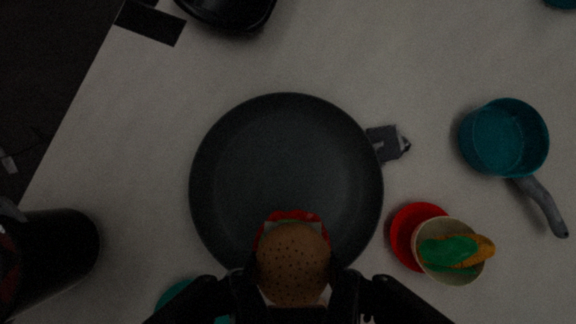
Prompt: Please give distance of the small blue pan at (513, 124) from the toy hamburger at (289, 261). Roughly is fine.
Response: 0.40 metres or so.

Prompt: Say which is nearer to the lens: the toy hamburger at (289, 261) or the point at (245, 217).
Response: Should be the toy hamburger at (289, 261).

Prompt: What is the distance between the point at (538, 91) and the toy corn at (437, 250), measured point to point? Roughly is fine.
Response: Around 0.32 metres.

